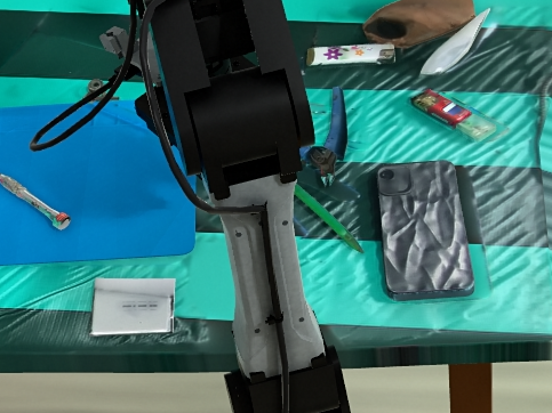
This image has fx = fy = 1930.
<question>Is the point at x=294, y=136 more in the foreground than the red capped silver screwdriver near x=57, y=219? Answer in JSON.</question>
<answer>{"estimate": true}</answer>
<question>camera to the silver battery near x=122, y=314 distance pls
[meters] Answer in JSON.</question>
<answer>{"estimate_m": 1.70}</answer>
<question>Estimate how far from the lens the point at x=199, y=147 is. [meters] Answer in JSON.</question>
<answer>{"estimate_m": 1.30}</answer>
